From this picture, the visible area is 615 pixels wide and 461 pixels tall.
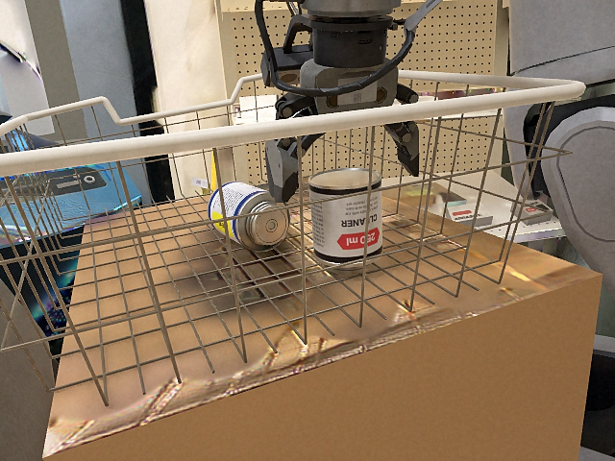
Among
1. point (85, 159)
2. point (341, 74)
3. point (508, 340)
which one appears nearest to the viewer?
point (85, 159)

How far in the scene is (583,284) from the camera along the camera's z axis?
400 millimetres

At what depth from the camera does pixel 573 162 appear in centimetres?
62.5

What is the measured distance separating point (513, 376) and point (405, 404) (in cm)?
11.1

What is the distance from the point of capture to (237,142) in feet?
0.821

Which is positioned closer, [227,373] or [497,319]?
[227,373]

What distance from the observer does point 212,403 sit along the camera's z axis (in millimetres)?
290

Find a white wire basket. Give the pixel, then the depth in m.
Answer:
(250, 131), 0.249 m

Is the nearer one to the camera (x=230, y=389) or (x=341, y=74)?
(x=230, y=389)

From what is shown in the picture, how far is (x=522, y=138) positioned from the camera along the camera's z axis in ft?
2.258

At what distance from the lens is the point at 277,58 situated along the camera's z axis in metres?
0.426

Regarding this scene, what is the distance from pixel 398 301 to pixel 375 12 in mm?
223

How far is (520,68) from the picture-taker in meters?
0.676

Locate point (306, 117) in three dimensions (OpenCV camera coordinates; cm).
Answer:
(-0.1, -6.5, 26.3)

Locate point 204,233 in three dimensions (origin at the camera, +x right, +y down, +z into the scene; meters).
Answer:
(-0.131, 0.004, 0.579)

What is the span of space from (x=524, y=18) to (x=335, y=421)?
612 millimetres

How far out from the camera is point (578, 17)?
59.1 centimetres

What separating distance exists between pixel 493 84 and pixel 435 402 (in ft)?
0.942
